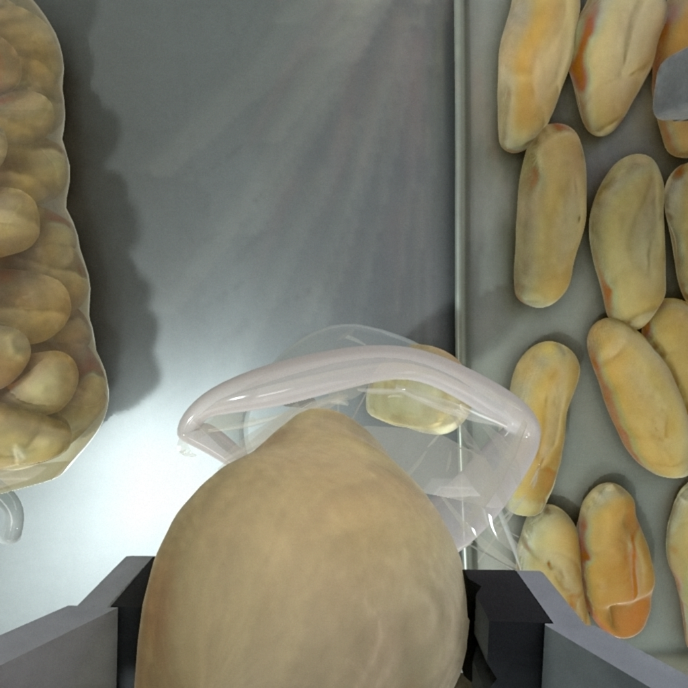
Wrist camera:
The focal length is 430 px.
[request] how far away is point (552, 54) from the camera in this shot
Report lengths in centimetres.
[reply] 35 cm.
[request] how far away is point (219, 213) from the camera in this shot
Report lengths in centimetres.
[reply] 40 cm.
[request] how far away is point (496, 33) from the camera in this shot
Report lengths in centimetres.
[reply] 39 cm.
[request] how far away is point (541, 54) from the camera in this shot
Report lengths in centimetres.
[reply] 35 cm.
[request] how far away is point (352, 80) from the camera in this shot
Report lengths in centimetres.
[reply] 40 cm.
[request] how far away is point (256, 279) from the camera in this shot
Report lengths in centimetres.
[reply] 41 cm.
